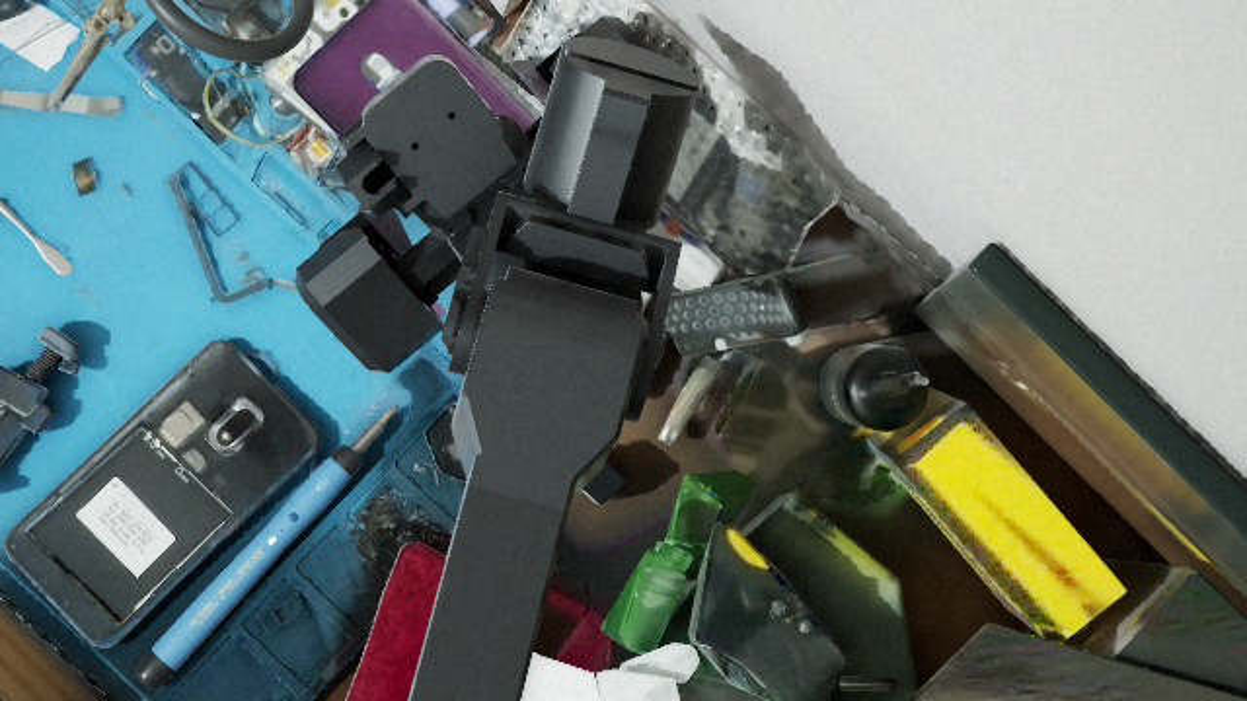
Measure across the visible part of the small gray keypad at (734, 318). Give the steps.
Actual span ~ 3.1 cm
Edges: (728, 282), (740, 346)
Span in pixels = sqrt((740 - 728)**2 + (346 - 282)**2) = 65 px
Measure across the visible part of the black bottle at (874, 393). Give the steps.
Actual span ~ 3.7 cm
Edges: (874, 345), (874, 430)
Span in pixels = 430 - 345 = 85 px
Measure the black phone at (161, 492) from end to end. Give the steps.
Actual span ~ 14.5 cm
Edges: (49, 600), (274, 385)
Span in pixels = sqrt((274 - 49)**2 + (600 - 385)**2) = 311 px
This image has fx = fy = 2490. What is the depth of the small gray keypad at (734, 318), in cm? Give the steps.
Distance = focal length * actual span / span in pixels = 2490 * 3.1 / 65 = 118.8 cm
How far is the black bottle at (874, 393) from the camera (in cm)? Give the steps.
Distance = focal length * actual span / span in pixels = 2490 * 3.7 / 85 = 108.4 cm
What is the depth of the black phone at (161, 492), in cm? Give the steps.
Distance = focal length * actual span / span in pixels = 2490 * 14.5 / 311 = 116.1 cm
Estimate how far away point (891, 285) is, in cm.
118.8
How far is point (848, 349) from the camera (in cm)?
116.2
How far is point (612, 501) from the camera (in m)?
1.20
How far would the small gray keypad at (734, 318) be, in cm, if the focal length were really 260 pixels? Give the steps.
Distance = focal length * actual span / span in pixels = 260 * 3.1 / 65 = 12.4 cm
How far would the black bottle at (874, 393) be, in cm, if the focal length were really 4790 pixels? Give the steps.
Distance = focal length * actual span / span in pixels = 4790 * 3.7 / 85 = 208.5 cm
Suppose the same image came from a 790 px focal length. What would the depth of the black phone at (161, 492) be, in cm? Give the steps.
Distance = focal length * actual span / span in pixels = 790 * 14.5 / 311 = 36.8 cm
